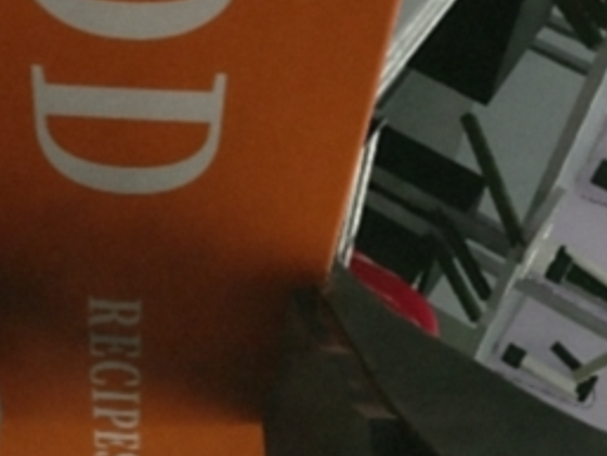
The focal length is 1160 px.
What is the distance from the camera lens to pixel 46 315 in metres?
0.12

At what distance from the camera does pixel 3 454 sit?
0.15m

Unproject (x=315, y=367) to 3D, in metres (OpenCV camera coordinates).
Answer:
(0.001, 0.012, 0.106)

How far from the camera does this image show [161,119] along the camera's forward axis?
95mm

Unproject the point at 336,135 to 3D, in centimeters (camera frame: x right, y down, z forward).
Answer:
(0.3, -0.8, 9.9)

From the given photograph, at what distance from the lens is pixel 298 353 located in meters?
0.12

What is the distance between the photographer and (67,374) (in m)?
0.13

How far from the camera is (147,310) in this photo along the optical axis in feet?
0.40

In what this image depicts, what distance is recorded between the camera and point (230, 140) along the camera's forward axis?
9.8 cm

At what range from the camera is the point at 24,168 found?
100mm

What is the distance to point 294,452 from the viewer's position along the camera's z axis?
0.403 feet
